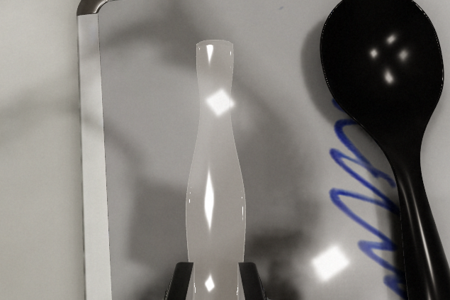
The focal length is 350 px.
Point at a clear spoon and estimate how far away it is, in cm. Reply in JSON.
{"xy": [215, 177], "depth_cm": 15.2}
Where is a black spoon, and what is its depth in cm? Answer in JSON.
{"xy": [373, 27], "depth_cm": 18.4}
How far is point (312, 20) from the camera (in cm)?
20.2
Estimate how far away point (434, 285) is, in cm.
14.3
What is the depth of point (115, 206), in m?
0.176
